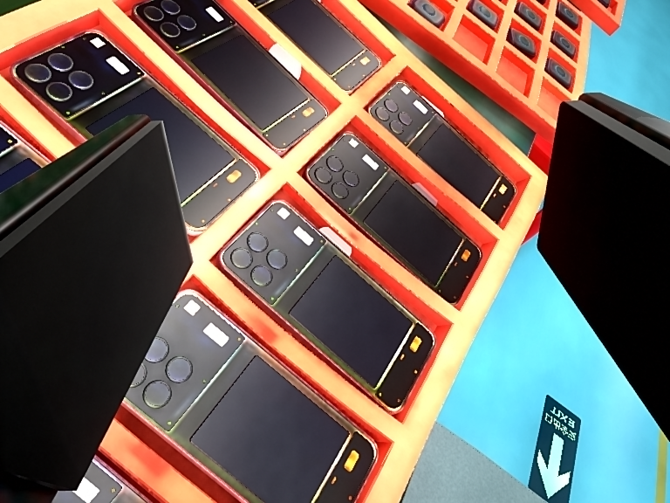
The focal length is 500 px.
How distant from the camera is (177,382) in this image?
28.9 cm

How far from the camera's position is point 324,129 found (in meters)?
0.42

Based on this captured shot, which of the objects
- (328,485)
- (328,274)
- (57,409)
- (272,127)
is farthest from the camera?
(272,127)

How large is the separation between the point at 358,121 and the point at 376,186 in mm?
66

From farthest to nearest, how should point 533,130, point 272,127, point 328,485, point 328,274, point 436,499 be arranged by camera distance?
1. point 436,499
2. point 533,130
3. point 272,127
4. point 328,274
5. point 328,485

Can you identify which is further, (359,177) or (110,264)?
(359,177)

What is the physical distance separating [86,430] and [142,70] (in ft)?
1.21

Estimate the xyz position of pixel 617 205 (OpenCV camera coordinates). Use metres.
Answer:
(0.037, -0.006, 0.067)

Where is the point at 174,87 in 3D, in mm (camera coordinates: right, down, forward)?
(-122, -124, 382)

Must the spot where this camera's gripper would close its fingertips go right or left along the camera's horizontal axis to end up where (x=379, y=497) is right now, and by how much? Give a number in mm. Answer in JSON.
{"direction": "right", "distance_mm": 22}

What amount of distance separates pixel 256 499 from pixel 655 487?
1.72 meters

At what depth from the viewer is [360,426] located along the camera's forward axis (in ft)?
1.09

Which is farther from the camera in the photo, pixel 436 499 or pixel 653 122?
pixel 436 499

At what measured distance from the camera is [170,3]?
1.351 ft

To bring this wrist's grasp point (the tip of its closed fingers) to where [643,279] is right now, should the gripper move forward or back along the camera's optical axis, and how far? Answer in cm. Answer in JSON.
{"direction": "back", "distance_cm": 3.1}

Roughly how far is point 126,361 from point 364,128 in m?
0.41

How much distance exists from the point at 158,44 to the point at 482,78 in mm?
404

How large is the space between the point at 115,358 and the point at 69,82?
339mm

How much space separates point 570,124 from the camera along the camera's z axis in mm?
80

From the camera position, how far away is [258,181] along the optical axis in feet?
1.23

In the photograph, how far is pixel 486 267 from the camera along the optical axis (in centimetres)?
43.0

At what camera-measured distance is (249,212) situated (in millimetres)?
358

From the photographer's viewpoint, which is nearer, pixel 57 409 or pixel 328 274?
pixel 57 409

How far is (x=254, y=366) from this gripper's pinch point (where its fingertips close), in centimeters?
24.3

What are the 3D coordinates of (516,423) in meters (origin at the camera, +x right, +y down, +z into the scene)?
(0.510, 0.483, 1.415)

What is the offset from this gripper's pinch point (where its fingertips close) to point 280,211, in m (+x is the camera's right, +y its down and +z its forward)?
(-0.045, -0.018, 0.280)

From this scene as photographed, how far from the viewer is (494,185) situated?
49.7 centimetres
